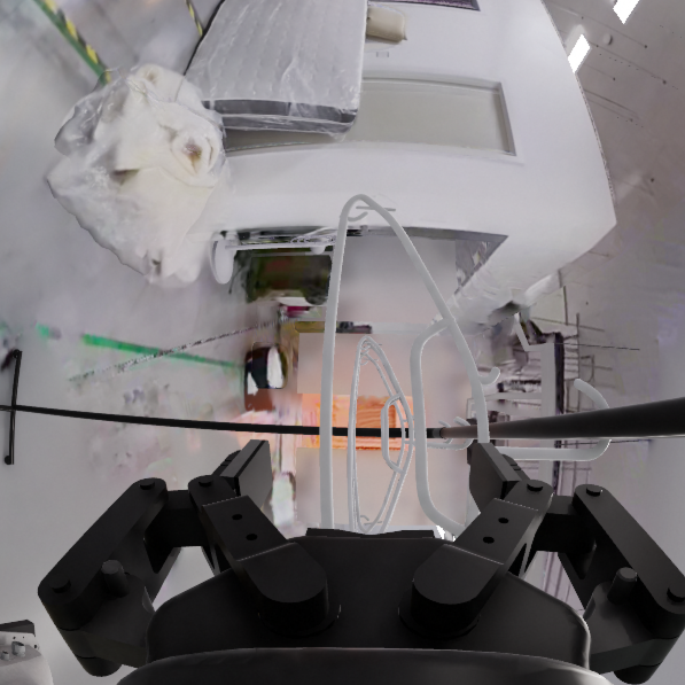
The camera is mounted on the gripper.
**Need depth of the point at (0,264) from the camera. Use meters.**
roughly 0.903 meters

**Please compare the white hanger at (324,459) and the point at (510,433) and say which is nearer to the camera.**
the white hanger at (324,459)

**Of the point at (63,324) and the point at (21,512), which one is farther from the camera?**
the point at (63,324)

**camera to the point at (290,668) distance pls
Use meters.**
roughly 0.020 meters

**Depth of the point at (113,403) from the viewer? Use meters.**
roughly 1.610 meters

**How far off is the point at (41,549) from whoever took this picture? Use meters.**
roughly 0.967 meters

